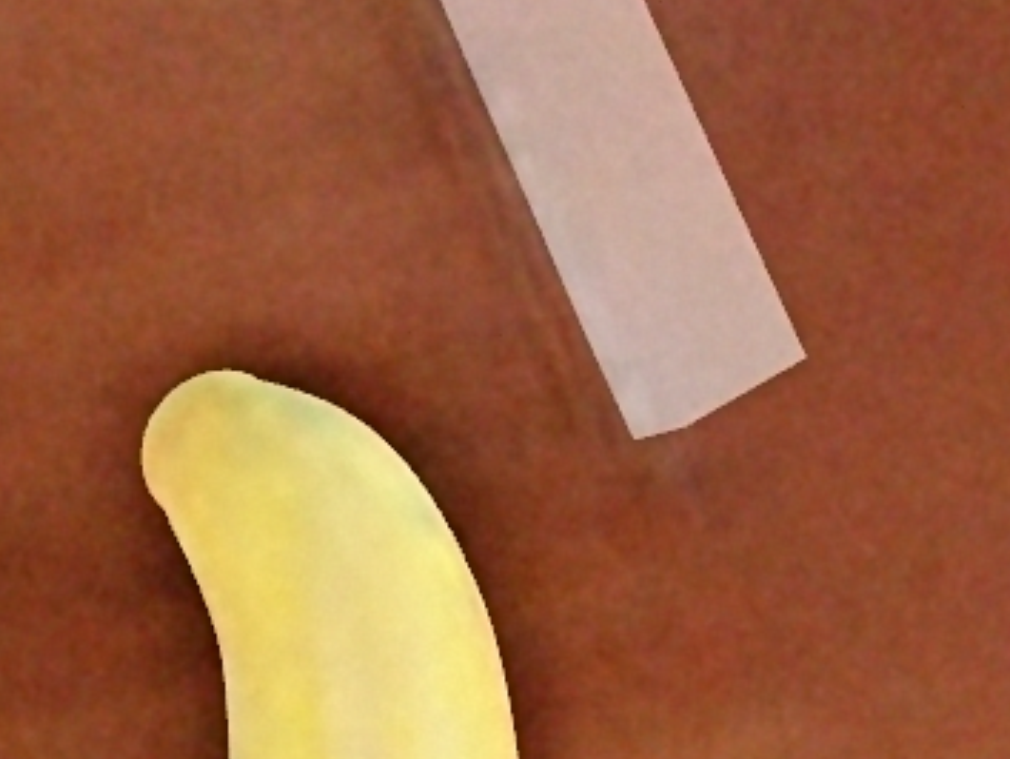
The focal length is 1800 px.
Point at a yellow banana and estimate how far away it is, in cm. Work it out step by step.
Location: (363, 603)
Edge pixels: (225, 693), (498, 649)
Apparent size = √((498 - 225)² + (693 - 649)²) = 277 px
Physical size ≈ 3.0 cm
Depth = focal length × physical size / apparent size = 1800 × 3.0 / 277 = 19.5 cm
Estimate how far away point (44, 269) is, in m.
0.221
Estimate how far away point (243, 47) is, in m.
0.228
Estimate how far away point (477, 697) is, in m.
0.190
